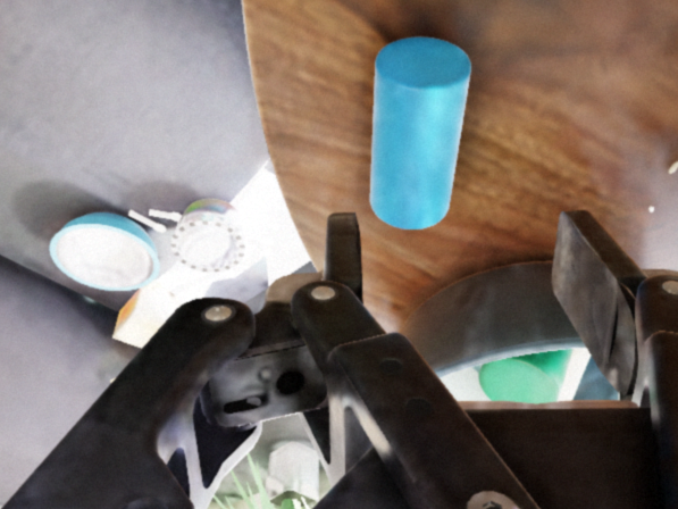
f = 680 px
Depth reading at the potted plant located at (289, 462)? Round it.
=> Roughly 142 centimetres from the viewpoint.
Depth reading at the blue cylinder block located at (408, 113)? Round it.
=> Roughly 21 centimetres from the viewpoint.
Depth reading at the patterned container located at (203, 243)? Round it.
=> Roughly 130 centimetres from the viewpoint.
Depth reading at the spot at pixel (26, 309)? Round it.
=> Roughly 134 centimetres from the viewpoint.
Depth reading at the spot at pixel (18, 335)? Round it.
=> Roughly 130 centimetres from the viewpoint.
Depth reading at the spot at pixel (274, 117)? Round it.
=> Roughly 24 centimetres from the viewpoint.
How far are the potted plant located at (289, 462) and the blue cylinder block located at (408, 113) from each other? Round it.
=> Somewhere around 131 centimetres.
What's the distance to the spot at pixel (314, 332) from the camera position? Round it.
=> The depth is 11 centimetres.
